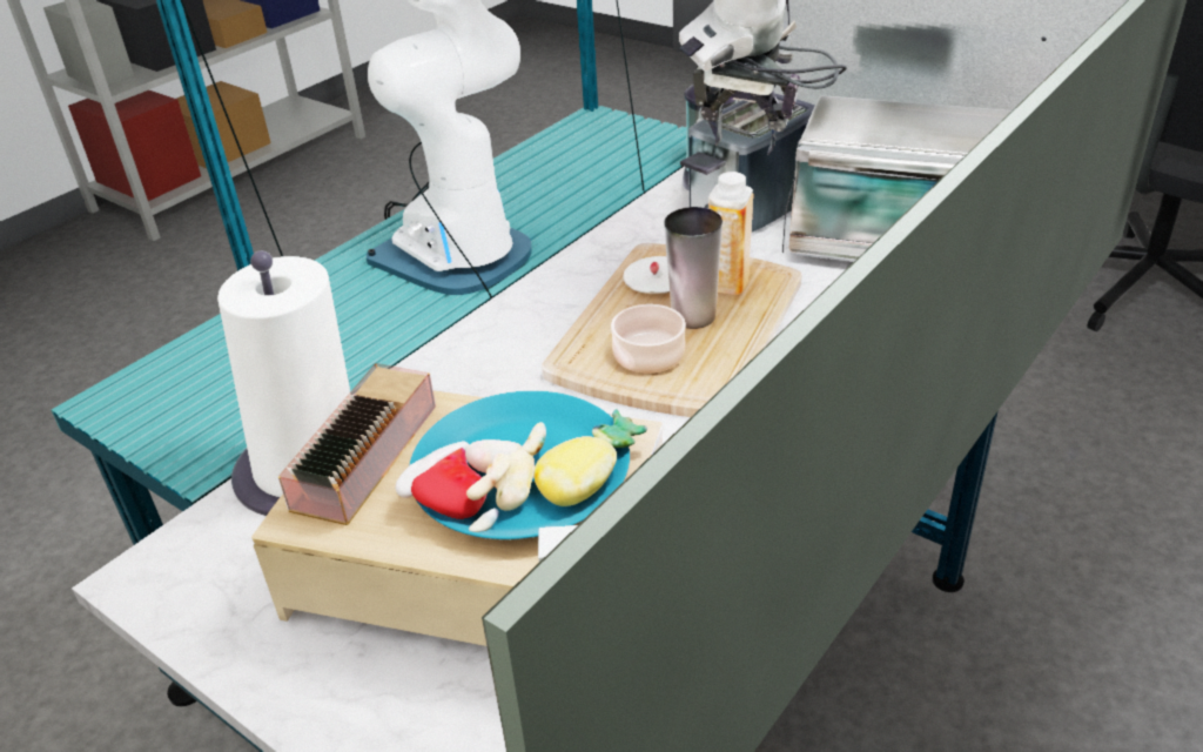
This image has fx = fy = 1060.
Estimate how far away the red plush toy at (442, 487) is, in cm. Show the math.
Actual size ~ 7.8 cm
Edges: (415, 498), (478, 473)
Size in the image = sqrt((478 - 415)**2 + (498 - 473)**2) = 68 px
Depth = focal length * actual size / size in the image = 1060 * 7.8 / 68 = 121.6 cm
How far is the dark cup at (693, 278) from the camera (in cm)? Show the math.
Actual size ~ 18.7 cm
Edges: (693, 206), (693, 328)
Size in the image = 328 - 206 = 122 px
Depth = focal length * actual size / size in the image = 1060 * 18.7 / 122 = 162.5 cm
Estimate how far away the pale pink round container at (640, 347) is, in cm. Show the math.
Actual size ~ 10.6 cm
Edges: (612, 338), (684, 338)
Size in the image = 684 - 612 = 72 px
Depth = focal length * actual size / size in the image = 1060 * 10.6 / 72 = 156.1 cm
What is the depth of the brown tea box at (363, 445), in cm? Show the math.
Actual size ~ 9.4 cm
Edges: (327, 418), (391, 466)
Size in the image = sqrt((391 - 327)**2 + (466 - 418)**2) = 80 px
Depth = focal length * actual size / size in the image = 1060 * 9.4 / 80 = 124.5 cm
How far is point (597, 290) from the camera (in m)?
1.796
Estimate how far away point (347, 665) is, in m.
1.197
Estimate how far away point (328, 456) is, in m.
1.187
